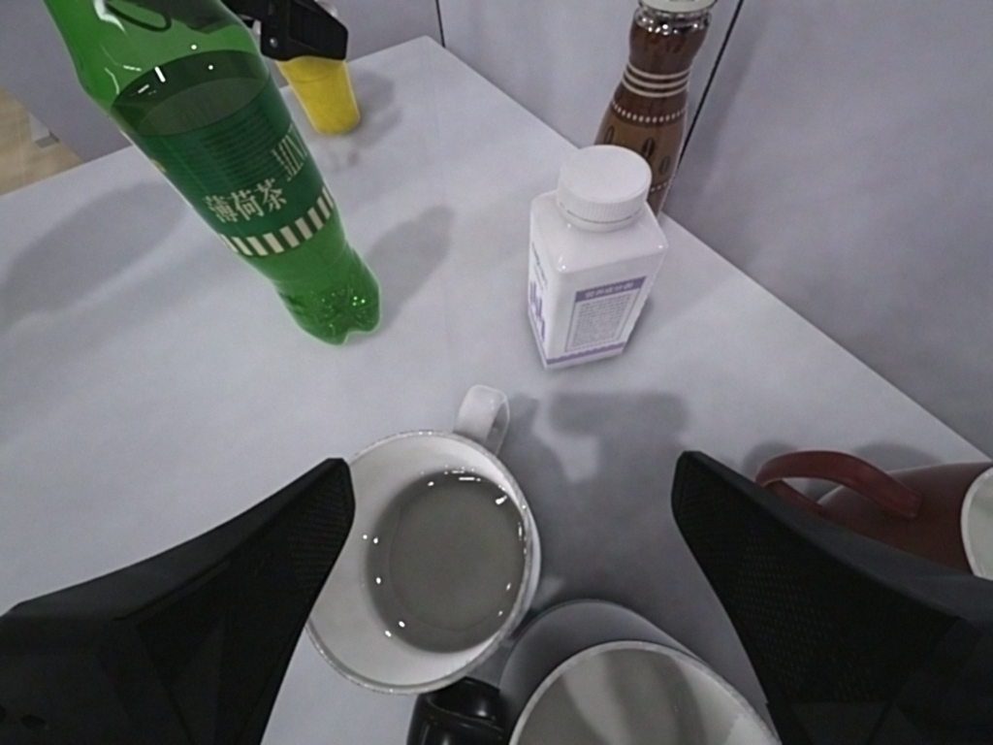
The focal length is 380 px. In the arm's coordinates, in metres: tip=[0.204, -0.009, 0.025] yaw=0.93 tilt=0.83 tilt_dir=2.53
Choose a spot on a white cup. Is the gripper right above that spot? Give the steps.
White cup: pixel (427, 522)
Spot straight below the gripper: (515, 514)
Error right in the image ≈ -0.045 m
Error up in the image ≈ -0.003 m
Image right, in the arm's axes = (cos(yaw), sin(yaw)) = (cos(0.93), sin(0.93)) = (0.598, 0.802)
Image up, in the arm's axes = (-sin(yaw), cos(yaw)) = (-0.802, 0.598)
Move = error right · image right + error up · image up = -0.045 · (0.598, 0.802) + (-0.003) · (-0.802, 0.598) = (-0.025, -0.038) m
Target = tip + move = (0.204, -0.009) + (-0.025, -0.038) = (0.179, -0.047) m
Distance to move = √((-0.025)² + (-0.038)²) = 0.045 m
Lined up (within 0.02 m)? 0.045 ≥ 0.02, so no
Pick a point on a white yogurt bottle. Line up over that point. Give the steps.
White yogurt bottle: pixel (590, 244)
Spot straight below the gripper: (515, 514)
Error right in the image ≈ 0.037 m
Error up in the image ≈ 0.104 m
Image right, in the arm's axes = (cos(yaw), sin(yaw)) = (cos(0.93), sin(0.93)) = (0.598, 0.802)
Image up, in the arm's axes = (-sin(yaw), cos(yaw)) = (-0.802, 0.598)
Move = error right · image right + error up · image up = 0.037 · (0.598, 0.802) + 0.104 · (-0.802, 0.598) = (-0.061, 0.092) m
Target = tip + move = (0.204, -0.009) + (-0.061, 0.092) = (0.143, 0.083) m
Distance to move = √((-0.061)² + 0.092²) = 0.110 m
Lined up before the move (within 0.02 m)? 0.110 ≥ 0.02, so no
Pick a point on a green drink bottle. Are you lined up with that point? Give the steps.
Green drink bottle: pixel (204, 103)
Spot straight below the gripper: (515, 514)
Error right in the image ≈ -0.104 m
Error up in the image ≈ 0.121 m
Image right, in the arm's axes = (cos(yaw), sin(yaw)) = (cos(0.93), sin(0.93)) = (0.598, 0.802)
Image up, in the arm's axes = (-sin(yaw), cos(yaw)) = (-0.802, 0.598)
Move = error right · image right + error up · image up = -0.104 · (0.598, 0.802) + 0.121 · (-0.802, 0.598) = (-0.159, -0.011) m
Target = tip + move = (0.204, -0.009) + (-0.159, -0.011) = (0.045, -0.020) m
Distance to move = √((-0.159)² + (-0.011)²) = 0.159 m
Lined up (within 0.02 m)? 0.159 ≥ 0.02, so no
